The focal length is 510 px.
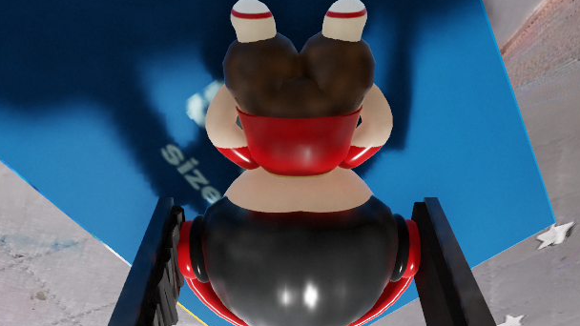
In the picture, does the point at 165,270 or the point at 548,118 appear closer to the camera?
the point at 165,270

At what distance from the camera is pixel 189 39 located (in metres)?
0.14

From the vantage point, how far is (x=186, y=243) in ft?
0.46

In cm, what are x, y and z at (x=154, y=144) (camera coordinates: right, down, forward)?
(-4.0, -0.6, 15.0)

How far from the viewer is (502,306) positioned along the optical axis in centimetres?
41.9

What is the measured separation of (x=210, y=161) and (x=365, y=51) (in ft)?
0.21

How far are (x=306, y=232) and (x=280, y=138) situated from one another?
0.02 meters

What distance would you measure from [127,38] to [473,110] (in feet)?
0.37

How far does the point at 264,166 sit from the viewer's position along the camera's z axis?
0.425 ft

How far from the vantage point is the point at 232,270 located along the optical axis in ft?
0.42

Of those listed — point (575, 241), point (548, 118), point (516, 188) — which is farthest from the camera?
point (575, 241)

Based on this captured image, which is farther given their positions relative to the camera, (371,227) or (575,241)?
(575,241)

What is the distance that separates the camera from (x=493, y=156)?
7.29 inches

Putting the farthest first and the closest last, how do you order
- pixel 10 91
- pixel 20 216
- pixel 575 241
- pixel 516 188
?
pixel 575 241, pixel 20 216, pixel 516 188, pixel 10 91

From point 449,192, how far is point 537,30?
0.14 metres

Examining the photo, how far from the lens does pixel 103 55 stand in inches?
5.22

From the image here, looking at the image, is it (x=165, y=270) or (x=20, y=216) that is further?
(x=20, y=216)

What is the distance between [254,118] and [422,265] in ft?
0.20

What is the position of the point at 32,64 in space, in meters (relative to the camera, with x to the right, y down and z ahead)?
(-0.066, -0.025, 0.130)

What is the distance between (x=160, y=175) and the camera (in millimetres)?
157

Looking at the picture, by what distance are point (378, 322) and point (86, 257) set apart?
22.2 centimetres

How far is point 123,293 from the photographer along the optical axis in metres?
0.12

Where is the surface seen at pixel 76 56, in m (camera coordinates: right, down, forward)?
(-0.055, -0.028, 0.131)
